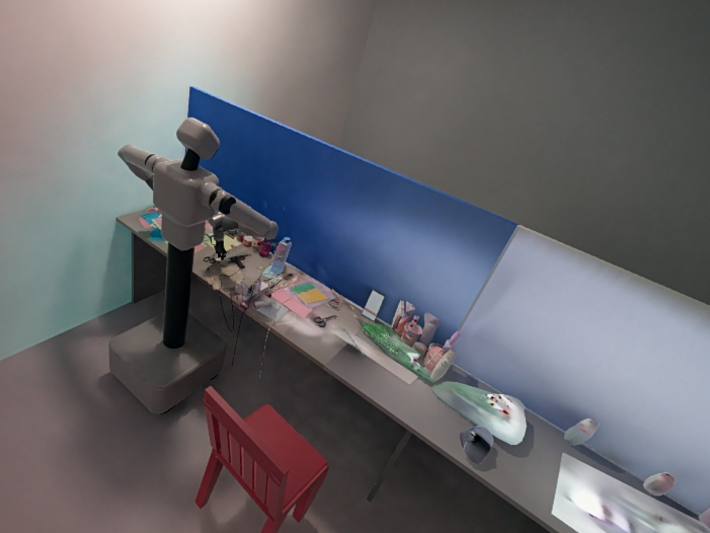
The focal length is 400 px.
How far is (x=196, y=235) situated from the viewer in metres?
1.810

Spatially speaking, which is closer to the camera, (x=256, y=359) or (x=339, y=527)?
(x=339, y=527)

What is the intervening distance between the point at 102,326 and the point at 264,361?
1096mm

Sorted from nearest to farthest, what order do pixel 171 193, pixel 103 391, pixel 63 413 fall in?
pixel 171 193
pixel 63 413
pixel 103 391

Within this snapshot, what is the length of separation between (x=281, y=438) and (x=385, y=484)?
786 mm

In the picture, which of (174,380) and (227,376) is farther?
(227,376)

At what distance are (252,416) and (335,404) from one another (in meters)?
0.845

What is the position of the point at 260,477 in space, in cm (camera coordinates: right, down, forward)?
(-34.4, 74.7, 138.9)

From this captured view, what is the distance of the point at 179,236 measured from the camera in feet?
5.731

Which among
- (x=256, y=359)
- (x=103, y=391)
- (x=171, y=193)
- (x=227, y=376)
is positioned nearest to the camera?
(x=171, y=193)

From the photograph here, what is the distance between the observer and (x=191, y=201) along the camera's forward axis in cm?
162.5

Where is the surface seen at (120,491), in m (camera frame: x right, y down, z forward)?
(-1.096, 1.048, 1.725)

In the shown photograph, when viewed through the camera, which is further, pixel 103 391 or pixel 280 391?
pixel 280 391

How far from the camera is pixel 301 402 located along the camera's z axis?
2476 millimetres

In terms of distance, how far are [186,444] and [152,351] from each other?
0.530 metres

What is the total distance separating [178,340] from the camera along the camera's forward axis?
2143mm

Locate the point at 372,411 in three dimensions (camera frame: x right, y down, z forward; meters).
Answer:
(0.079, 0.927, 2.604)

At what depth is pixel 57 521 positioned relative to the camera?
61.06 inches

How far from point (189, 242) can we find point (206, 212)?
0.587ft

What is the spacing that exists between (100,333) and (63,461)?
2.798 feet

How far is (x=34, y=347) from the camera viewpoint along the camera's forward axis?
214.7 cm

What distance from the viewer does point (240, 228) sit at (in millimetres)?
1903

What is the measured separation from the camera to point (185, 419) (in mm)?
2123
